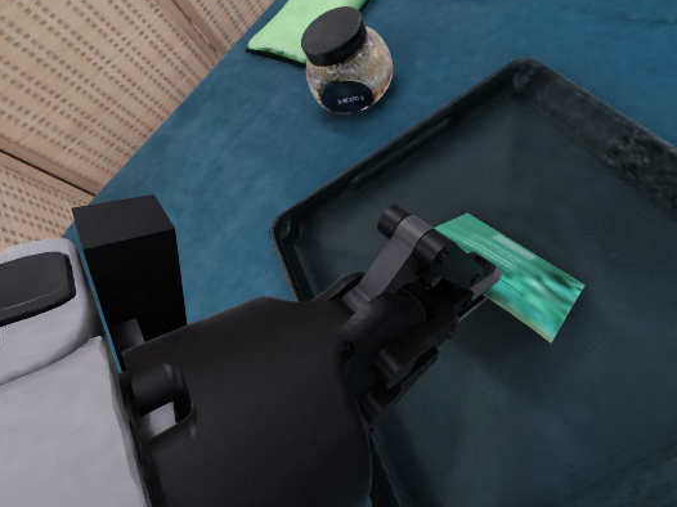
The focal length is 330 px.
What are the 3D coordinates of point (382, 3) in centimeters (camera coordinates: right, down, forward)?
(6.2, -34.0, 40.1)

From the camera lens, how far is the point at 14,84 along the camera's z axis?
1.870ft

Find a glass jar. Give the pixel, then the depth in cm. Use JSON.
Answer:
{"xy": [353, 76], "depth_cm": 30.2}

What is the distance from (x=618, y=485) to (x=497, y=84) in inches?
11.17

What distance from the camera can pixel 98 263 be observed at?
0.104 metres

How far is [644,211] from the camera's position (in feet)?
0.716

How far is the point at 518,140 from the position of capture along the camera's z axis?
268mm

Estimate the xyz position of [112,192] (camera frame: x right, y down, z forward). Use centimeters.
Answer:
(-33.4, -9.8, 49.1)

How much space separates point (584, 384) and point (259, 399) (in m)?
0.216

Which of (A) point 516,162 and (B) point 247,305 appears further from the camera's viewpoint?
(A) point 516,162

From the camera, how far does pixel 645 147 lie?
20.6 cm

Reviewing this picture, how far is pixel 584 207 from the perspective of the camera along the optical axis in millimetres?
233

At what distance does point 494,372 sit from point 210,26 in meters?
0.945

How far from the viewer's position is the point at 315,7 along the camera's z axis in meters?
0.425

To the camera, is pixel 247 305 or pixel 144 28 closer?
pixel 247 305

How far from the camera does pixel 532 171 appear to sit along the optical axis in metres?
0.256

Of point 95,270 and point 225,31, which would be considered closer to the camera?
point 95,270

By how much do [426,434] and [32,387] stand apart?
222 mm
